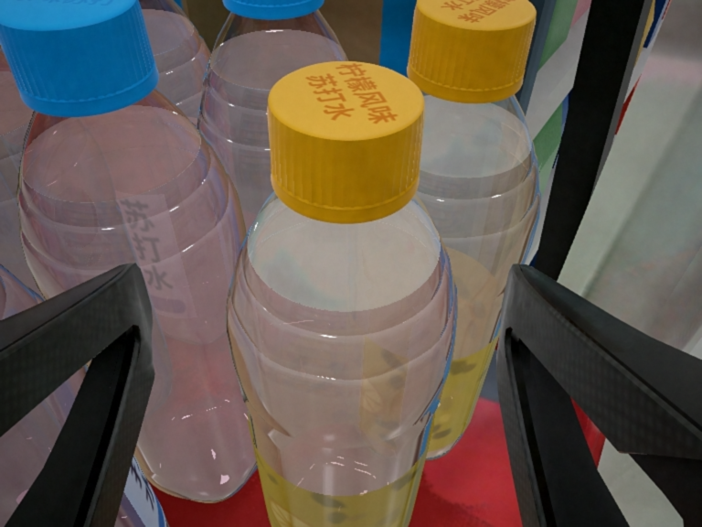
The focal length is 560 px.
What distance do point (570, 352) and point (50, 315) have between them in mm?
71

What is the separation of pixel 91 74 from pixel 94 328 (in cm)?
6.3

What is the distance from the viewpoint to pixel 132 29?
123 mm

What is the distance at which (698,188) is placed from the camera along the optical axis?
0.20 m

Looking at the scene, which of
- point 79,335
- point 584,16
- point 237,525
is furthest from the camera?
point 584,16

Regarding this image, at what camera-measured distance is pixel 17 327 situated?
0.241 ft

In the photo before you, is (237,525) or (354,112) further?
(237,525)

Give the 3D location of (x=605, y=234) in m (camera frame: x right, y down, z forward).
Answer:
(0.109, -0.012, 0.240)

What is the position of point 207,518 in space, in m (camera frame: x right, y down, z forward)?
(-0.062, 0.110, 0.243)

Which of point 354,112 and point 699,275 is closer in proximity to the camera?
point 354,112

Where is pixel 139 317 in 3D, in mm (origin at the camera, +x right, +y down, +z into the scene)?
(-38, 10, 101)

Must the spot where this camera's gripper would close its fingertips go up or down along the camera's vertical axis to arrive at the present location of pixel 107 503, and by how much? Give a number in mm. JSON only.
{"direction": "down", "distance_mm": 32}

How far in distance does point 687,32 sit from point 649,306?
11.3 cm

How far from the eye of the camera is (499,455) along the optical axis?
10.47 inches

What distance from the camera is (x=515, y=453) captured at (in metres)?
0.09

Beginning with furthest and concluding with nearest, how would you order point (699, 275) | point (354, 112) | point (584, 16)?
point (584, 16)
point (699, 275)
point (354, 112)

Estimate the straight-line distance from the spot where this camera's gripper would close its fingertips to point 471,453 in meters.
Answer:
0.19

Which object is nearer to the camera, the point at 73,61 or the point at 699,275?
the point at 73,61

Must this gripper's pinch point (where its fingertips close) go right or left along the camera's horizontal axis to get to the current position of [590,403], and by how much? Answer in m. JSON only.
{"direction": "right", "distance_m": 0.035}

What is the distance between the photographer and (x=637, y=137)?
209 millimetres

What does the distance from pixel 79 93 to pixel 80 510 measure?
0.276 ft

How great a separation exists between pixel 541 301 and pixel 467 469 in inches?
7.84

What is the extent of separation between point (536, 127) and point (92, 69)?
360 mm

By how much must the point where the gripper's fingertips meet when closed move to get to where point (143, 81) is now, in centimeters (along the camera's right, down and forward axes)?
(-4.2, -4.8, 2.3)

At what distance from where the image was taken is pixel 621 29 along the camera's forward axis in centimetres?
23.5

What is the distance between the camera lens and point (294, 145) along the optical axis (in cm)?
10.0

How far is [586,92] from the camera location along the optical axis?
25.9 centimetres
